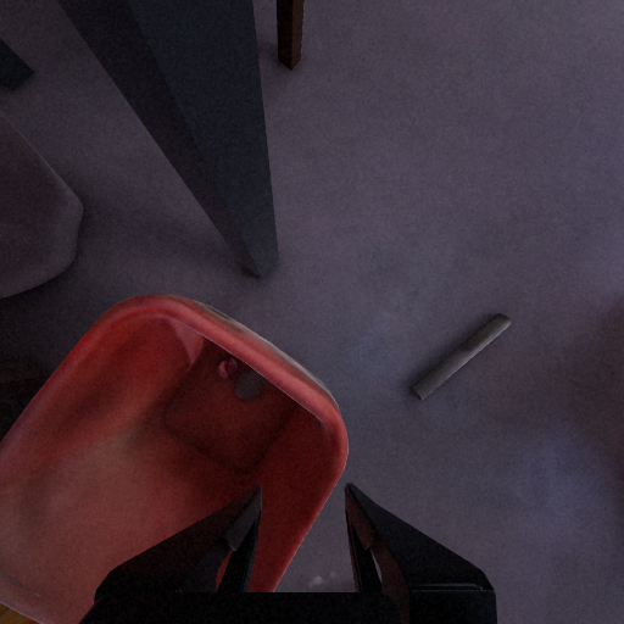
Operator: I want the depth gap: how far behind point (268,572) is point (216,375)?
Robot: 165 millimetres
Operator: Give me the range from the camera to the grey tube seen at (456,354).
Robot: 360 millimetres
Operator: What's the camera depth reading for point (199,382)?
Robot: 309 millimetres
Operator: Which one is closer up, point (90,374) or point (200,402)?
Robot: Point (90,374)
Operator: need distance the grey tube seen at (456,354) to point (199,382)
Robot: 392 millimetres
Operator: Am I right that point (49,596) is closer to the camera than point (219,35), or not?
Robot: No
